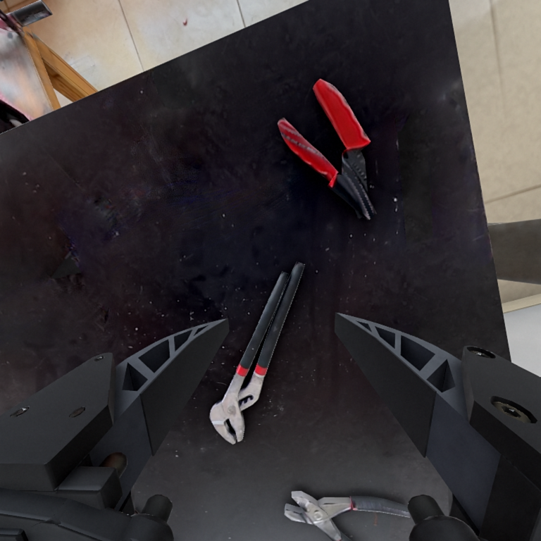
- The red handled wire stripper seen at (352,165) — depth, in centimetres? Just the number.
= 16.7
- The water pump pliers seen at (232,406) — depth, in centimetres? Just the number.
= 20.6
- The slip joint pliers seen at (328,507) — depth, in centimetres? Just the number.
= 21.7
